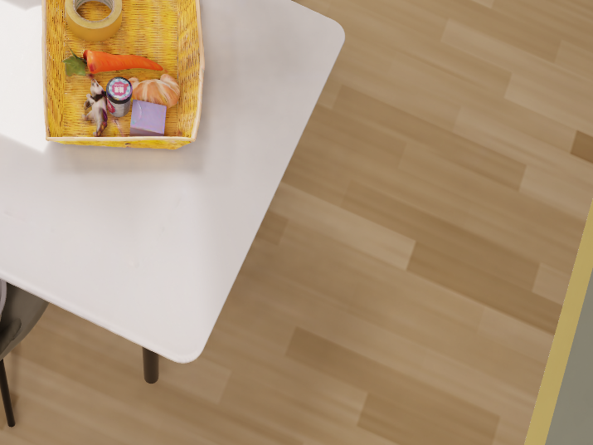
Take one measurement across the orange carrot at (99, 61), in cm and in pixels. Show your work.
Real span: about 18.0 cm
Edge pixels: (61, 61), (154, 61)
Span in pixels = 154 - 61 = 93 px
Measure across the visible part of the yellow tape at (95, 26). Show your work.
Real span: about 10.8 cm
Edge pixels: (66, 20), (121, 20)
Span in pixels = 121 - 66 = 55 px
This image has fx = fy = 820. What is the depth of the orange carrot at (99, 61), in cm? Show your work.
Distance from the camera = focal length * real span / span in pixels = 820 * 18.0 / 93 = 158.7 cm
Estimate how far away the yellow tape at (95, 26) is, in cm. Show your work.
Distance from the camera = focal length * real span / span in pixels = 820 * 10.8 / 55 = 161.0 cm
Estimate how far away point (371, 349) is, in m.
2.31
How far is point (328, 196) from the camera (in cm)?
243.6
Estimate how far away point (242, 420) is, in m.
2.21
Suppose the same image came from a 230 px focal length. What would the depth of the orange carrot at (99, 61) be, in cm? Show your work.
Distance from the camera = focal length * real span / span in pixels = 230 * 18.0 / 93 = 44.5 cm
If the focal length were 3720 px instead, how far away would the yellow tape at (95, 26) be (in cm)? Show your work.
Distance from the camera = focal length * real span / span in pixels = 3720 * 10.8 / 55 = 730.5 cm
